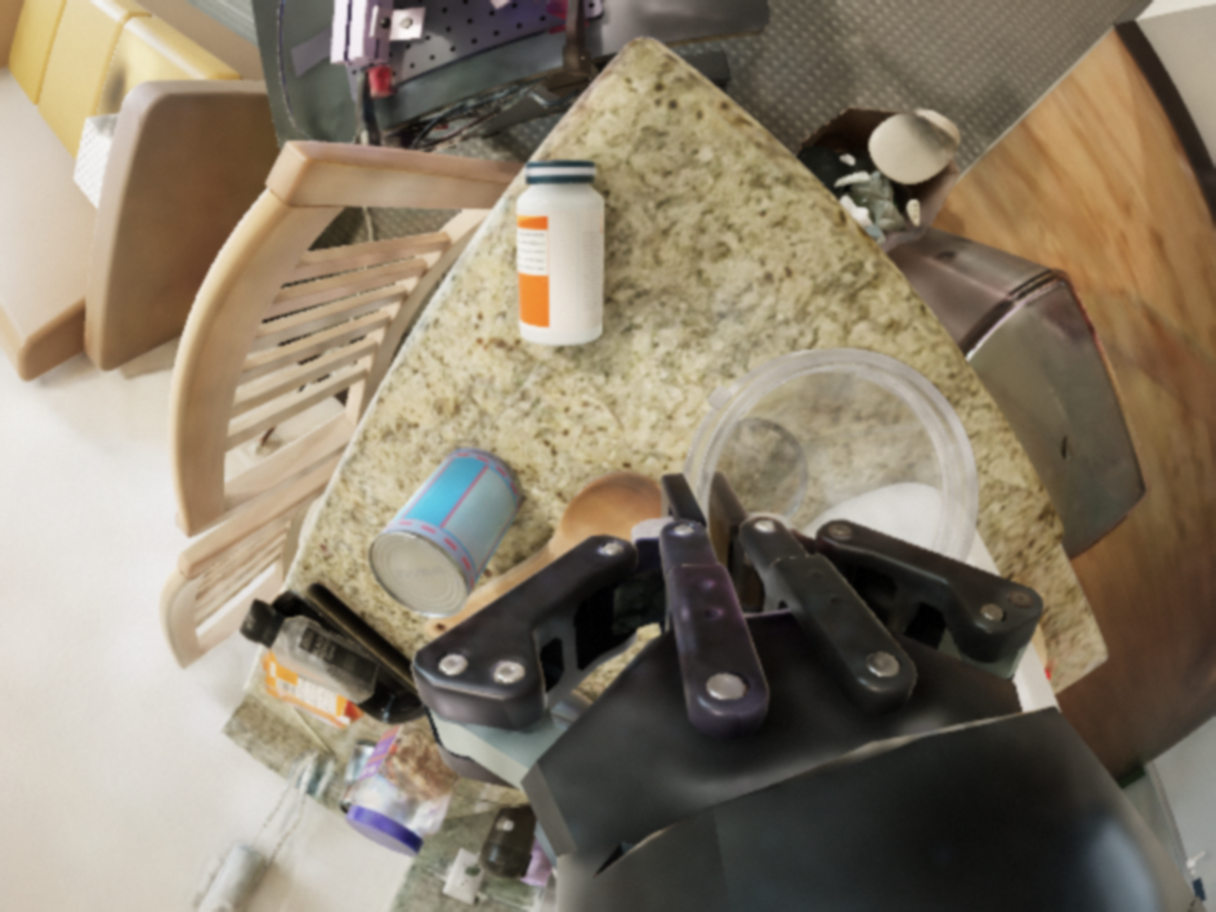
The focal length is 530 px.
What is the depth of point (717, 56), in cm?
87.1
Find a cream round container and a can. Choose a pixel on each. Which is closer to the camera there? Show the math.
Cream round container: pixel (924, 156), depth ≈ 67.1 cm
Can: pixel (474, 496), depth ≈ 35.8 cm
Depths: 35.8 < 67.1
Answer: can
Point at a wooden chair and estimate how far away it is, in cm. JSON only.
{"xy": [242, 295], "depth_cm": 31.7}
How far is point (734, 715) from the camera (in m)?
0.066
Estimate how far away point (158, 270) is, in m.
0.896
